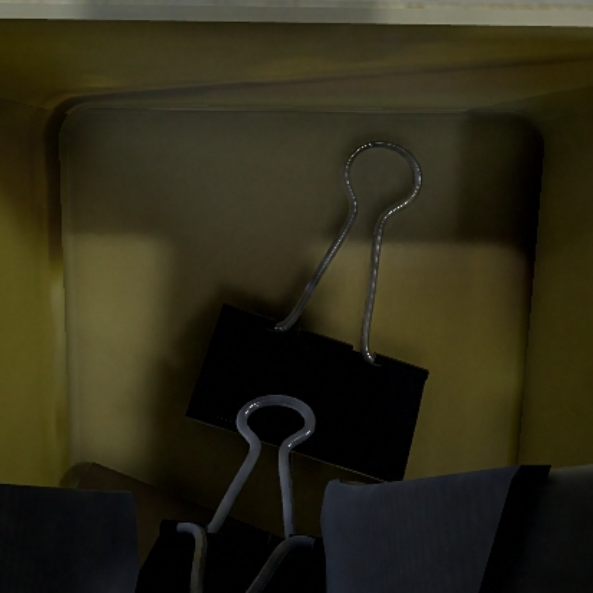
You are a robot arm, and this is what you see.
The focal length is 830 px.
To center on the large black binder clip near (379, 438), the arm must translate right.
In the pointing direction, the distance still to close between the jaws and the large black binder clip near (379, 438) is 10.4 cm.
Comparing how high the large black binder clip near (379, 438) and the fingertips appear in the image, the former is higher.
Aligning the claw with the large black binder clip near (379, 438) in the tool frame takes 2.9 cm right and 2.2 cm down.
